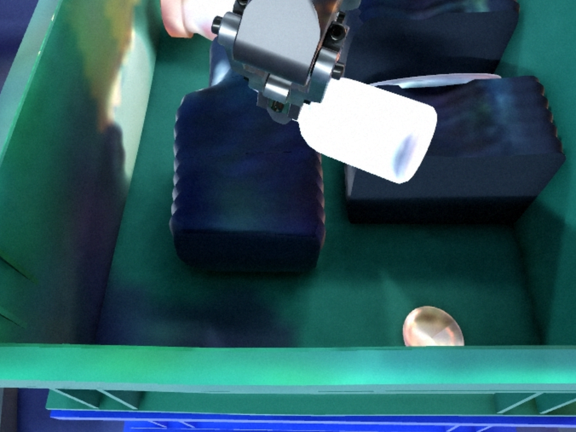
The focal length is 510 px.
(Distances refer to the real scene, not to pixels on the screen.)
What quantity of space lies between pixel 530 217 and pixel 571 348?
0.211 m

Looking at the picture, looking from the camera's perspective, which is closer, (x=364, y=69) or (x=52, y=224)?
(x=52, y=224)

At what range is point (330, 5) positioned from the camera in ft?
0.482

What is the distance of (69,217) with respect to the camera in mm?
393

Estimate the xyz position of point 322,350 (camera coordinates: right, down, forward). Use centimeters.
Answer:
(1.7, 6.6, 25.3)

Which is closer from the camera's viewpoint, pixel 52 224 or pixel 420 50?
pixel 52 224

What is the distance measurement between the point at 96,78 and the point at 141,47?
121 mm

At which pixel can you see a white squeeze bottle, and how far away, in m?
(383, 135), 0.232 m

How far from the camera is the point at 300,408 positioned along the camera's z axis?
1.251 feet

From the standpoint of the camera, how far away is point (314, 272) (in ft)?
1.488

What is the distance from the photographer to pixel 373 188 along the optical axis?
1.385 feet

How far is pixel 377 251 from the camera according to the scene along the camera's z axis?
1.515 feet

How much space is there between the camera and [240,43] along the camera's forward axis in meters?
0.151

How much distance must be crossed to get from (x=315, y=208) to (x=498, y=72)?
0.858 feet

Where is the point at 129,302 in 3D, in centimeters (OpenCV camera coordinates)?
(-13.8, 7.6, 44.4)

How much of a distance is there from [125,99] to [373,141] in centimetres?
34.0

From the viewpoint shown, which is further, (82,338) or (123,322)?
(123,322)

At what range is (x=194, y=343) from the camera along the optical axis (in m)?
0.425
